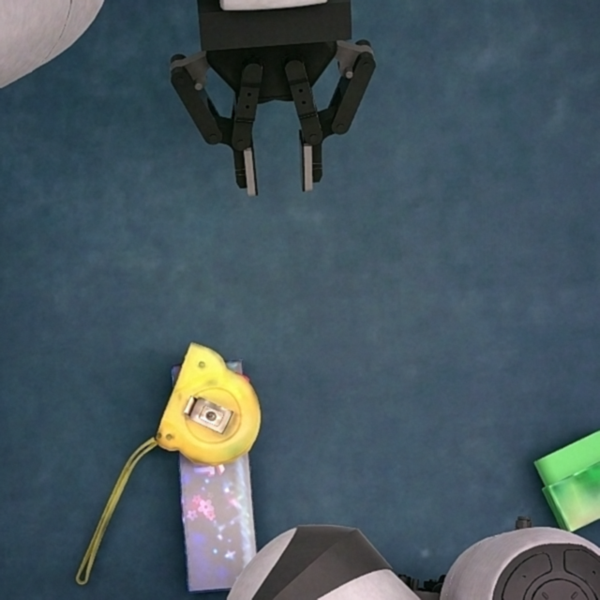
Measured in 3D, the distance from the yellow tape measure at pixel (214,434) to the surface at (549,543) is thirty-nine centimetres.
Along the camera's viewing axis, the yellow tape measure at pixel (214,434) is one hundred twenty-eight centimetres out.
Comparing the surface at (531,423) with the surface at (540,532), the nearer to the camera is the surface at (540,532).
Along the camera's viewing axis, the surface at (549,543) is ninety-four centimetres out.
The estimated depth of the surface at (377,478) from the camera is one hundred thirty-five centimetres.
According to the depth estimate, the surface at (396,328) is one hundred thirty-seven centimetres from the camera.
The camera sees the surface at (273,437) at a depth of one hundred thirty-six centimetres.
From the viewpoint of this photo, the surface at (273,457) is one hundred thirty-five centimetres away.
